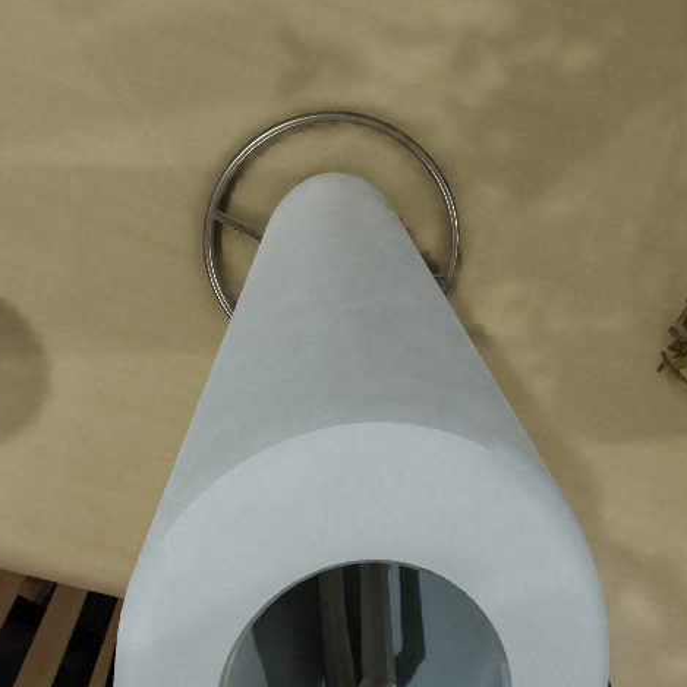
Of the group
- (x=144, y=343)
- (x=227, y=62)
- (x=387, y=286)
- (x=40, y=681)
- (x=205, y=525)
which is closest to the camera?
(x=205, y=525)

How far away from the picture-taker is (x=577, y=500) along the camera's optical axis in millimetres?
430

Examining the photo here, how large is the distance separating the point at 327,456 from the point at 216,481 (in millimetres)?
13

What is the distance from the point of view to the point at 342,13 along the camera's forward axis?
0.318 metres

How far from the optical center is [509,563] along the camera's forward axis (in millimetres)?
77

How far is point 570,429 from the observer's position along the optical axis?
410 millimetres

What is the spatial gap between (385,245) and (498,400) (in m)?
0.082

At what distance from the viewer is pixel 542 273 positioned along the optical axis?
1.220 feet

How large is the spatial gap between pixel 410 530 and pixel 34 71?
0.325 metres

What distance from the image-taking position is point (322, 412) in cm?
7.5

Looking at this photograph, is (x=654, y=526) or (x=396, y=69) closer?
(x=396, y=69)

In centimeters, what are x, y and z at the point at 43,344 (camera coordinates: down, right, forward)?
(0.1, -16.6, 37.0)

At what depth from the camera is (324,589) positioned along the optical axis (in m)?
0.132

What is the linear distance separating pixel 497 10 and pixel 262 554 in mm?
316

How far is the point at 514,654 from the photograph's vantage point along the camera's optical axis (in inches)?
3.18

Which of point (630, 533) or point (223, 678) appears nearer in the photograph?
point (223, 678)

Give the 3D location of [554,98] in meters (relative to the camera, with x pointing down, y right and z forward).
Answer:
(-0.121, 0.104, 0.338)
